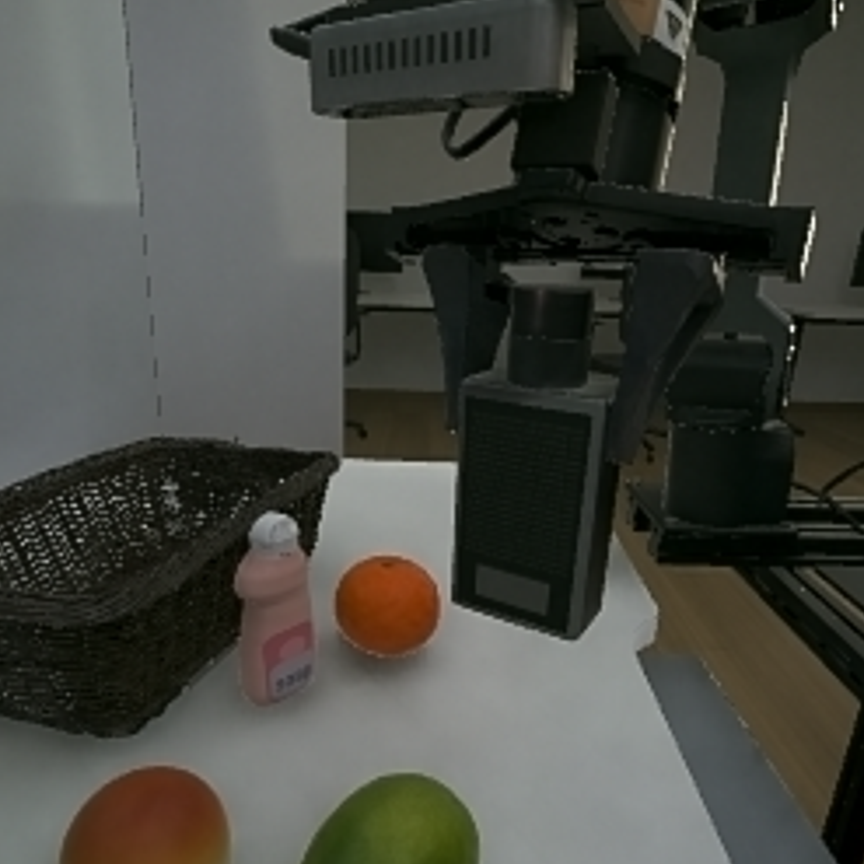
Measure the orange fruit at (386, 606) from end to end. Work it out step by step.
Real size ~ 6.9 cm
Edge pixels: (336, 606), (440, 606)
Size in the image = 440 - 336 = 104 px
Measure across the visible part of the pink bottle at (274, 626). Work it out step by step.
Real size ~ 4.3 cm
Edge pixels: (241, 627), (314, 625)
Size in the image = sqrt((314 - 241)**2 + (627 - 625)**2) = 73 px
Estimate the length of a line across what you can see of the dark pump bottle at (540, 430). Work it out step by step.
Real size ~ 13.7 cm
Edge pixels: (531, 629), (547, 284)
Size in the image = sqrt((547 - 531)**2 + (629 - 284)**2) = 345 px
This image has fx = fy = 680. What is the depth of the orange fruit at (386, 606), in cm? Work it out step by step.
Depth = focal length * real size / size in the image = 680 * 6.9 / 104 = 45.1 cm
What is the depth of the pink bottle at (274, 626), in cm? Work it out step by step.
Depth = focal length * real size / size in the image = 680 * 4.3 / 73 = 40.1 cm
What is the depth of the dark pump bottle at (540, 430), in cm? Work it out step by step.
Depth = focal length * real size / size in the image = 680 * 13.7 / 345 = 27.0 cm
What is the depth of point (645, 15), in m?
0.235
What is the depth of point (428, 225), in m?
0.288
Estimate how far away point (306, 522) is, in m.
0.533
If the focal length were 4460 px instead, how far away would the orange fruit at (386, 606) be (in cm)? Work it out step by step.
Depth = focal length * real size / size in the image = 4460 * 6.9 / 104 = 295.9 cm
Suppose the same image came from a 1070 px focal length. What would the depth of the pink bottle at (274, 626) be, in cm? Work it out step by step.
Depth = focal length * real size / size in the image = 1070 * 4.3 / 73 = 63.0 cm
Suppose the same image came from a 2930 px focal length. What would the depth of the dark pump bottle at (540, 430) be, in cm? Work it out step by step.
Depth = focal length * real size / size in the image = 2930 * 13.7 / 345 = 116.4 cm
